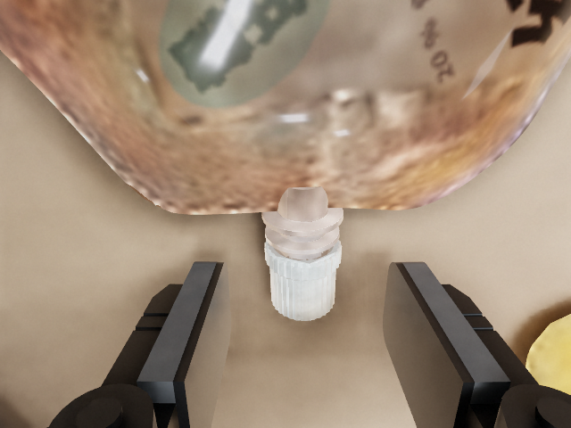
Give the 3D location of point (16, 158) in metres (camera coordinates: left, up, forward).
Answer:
(0.065, 0.014, 0.094)

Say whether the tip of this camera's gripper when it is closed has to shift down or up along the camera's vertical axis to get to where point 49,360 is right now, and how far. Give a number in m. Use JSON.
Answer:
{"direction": "down", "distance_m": 0.023}

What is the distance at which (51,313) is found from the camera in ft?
0.365

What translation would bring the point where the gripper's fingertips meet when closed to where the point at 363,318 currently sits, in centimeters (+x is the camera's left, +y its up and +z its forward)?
(-1.7, -0.9, 2.6)

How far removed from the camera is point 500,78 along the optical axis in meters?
0.068

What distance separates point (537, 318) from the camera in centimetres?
11.2

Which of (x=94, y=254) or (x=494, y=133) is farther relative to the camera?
(x=94, y=254)

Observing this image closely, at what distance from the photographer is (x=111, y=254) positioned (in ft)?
0.342

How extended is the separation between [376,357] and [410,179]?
6.2 cm

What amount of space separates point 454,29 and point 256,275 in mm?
73

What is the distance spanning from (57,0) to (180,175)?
0.033 meters

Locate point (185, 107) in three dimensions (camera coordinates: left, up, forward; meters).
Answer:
(0.017, 0.018, 0.065)

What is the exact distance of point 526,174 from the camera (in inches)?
3.78

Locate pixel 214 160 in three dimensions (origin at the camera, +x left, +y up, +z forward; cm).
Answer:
(1.3, 1.0, 7.2)

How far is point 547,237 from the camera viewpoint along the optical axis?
4.04 inches

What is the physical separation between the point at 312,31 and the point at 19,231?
0.299 feet

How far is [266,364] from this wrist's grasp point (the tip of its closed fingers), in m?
0.042

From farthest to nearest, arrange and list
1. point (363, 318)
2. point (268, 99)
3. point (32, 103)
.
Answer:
1. point (363, 318)
2. point (32, 103)
3. point (268, 99)

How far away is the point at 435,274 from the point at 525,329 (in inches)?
1.36

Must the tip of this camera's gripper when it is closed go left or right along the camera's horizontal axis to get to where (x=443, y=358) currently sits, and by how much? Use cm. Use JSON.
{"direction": "right", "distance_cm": 1.9}

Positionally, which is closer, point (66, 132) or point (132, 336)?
point (132, 336)

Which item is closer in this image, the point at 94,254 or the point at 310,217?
the point at 310,217

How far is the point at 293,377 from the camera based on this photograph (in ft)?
0.395

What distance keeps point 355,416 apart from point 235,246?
0.072 meters

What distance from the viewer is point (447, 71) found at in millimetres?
65

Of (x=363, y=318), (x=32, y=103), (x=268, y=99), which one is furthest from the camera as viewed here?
(x=363, y=318)

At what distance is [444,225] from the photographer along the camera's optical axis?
0.101m
